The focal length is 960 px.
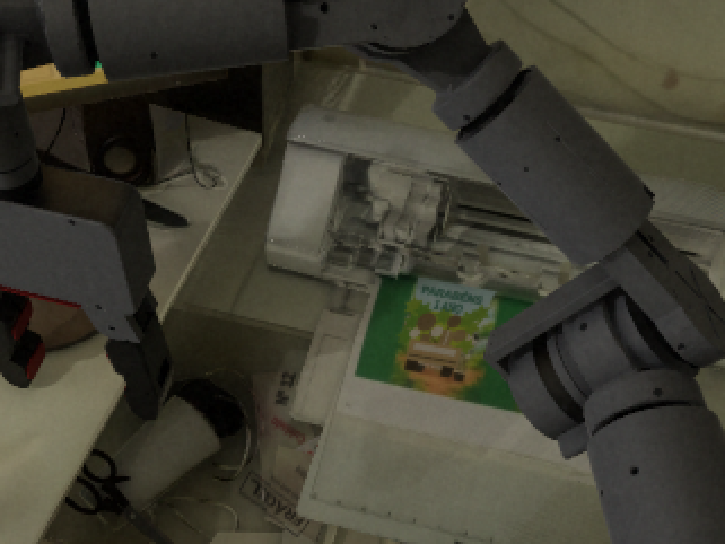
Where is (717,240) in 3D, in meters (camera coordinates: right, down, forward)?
(0.395, -0.035, 1.078)

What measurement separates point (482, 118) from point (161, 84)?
45.0 centimetres

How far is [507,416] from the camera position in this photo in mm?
1018

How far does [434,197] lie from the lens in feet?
3.585

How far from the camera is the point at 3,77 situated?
0.518 metres

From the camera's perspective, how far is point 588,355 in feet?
2.272

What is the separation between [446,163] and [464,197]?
5.6 centimetres

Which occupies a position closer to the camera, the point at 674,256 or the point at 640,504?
the point at 640,504

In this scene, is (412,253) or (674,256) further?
(412,253)

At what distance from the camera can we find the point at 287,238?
110.4 cm

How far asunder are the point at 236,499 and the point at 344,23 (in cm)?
72.9

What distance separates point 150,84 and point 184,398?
1.333 feet

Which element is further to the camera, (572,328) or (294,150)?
(294,150)

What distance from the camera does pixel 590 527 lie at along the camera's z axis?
0.962 m

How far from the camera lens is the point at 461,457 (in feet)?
3.262

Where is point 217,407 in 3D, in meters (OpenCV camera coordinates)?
(-0.178, 0.167, 1.174)

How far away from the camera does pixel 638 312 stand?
0.690 metres
